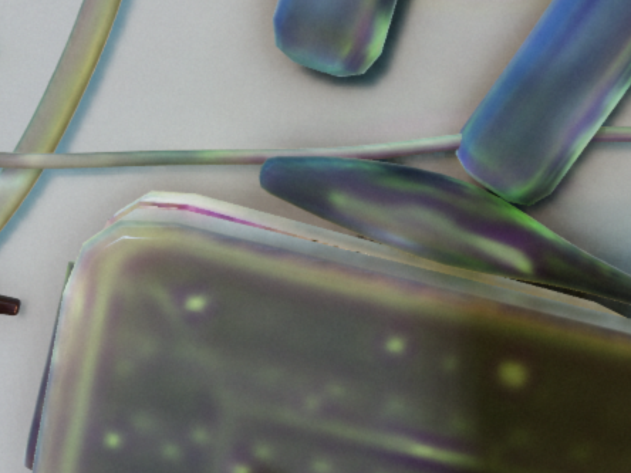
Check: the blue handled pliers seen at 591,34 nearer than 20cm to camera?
Yes.
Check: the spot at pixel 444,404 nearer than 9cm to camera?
No.
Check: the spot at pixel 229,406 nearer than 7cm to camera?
No.
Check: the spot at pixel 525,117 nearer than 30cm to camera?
Yes.
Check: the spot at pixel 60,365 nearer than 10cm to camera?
No.
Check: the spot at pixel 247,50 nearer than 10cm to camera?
No.
